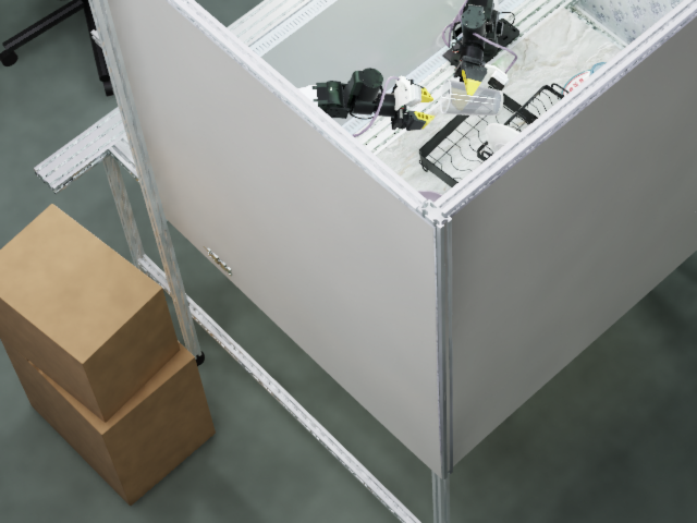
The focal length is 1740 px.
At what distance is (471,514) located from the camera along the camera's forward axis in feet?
15.67

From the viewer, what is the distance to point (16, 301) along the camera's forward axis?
431.5 cm

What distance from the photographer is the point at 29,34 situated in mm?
5639

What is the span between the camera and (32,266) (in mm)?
4366

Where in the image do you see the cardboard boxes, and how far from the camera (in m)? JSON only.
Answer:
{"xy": [130, 425], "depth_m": 4.543}

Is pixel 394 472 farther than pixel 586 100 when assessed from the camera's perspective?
Yes

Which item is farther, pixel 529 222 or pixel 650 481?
pixel 650 481

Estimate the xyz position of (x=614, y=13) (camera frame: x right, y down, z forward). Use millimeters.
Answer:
(709, -660, 4642)

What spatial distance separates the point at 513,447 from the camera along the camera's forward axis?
4875 millimetres

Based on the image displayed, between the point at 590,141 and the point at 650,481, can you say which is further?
the point at 650,481

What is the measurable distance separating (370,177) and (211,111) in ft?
1.92

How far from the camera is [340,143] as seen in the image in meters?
3.27

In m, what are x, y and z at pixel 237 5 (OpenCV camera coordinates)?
(-0.367, -0.847, 5.782)

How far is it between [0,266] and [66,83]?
55.47 inches

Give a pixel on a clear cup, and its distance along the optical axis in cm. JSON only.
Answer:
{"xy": [485, 105], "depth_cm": 422.3}

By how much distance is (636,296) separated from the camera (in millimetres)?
4234

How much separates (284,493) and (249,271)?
2.930 feet

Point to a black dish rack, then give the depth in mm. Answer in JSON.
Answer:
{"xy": [429, 147], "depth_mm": 4420}

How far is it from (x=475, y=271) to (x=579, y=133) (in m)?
0.34

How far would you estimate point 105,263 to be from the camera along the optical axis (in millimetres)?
4359
